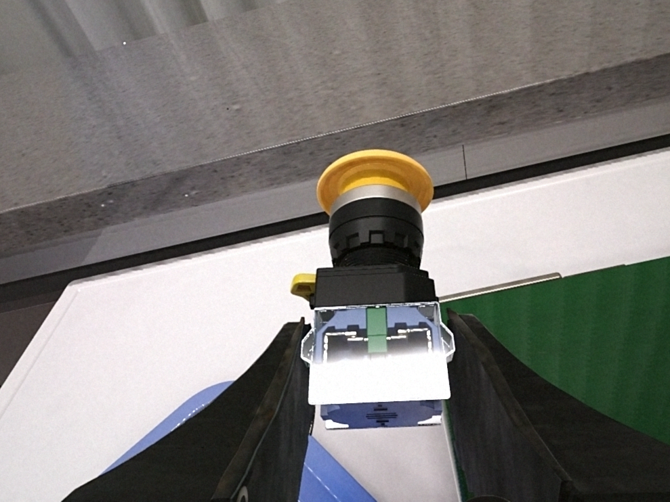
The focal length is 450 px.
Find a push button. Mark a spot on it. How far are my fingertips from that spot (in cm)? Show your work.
Where the fingertips would meet: at (378, 334), depth ≈ 12.1 cm
Push button: at (385, 347), depth ≈ 10.3 cm
Forward = object depth − fingertip depth = 10.3 − 12.1 = -1.8 cm
Right of the fingertips ≈ 0.2 cm
Down from the fingertips ≈ -0.1 cm
Distance = √(forward² + right² + down²) = √((-1.8)² + 0.2² + (-0.1)²) = 1.8 cm
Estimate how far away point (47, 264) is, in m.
0.441
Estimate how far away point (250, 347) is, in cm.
32.9
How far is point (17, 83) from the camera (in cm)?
76.6
